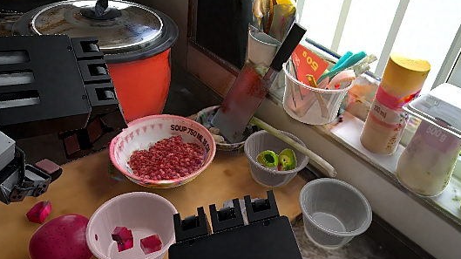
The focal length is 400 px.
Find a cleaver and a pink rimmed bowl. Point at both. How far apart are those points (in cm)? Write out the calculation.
Cleaver: pixel (255, 79), depth ≈ 78.3 cm
Pink rimmed bowl: pixel (132, 139), depth ≈ 74.3 cm
Difference in the image plane ≈ 25.8 cm
Depth difference = 78.3 - 74.3 = 4.0 cm
Straight-line distance = √(difference in the image plane² + depth difference²) = √(25.8² + 4.0²) = 26.1 cm
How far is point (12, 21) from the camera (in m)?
0.794
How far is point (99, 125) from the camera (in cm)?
50.8
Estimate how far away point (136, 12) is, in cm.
79.5
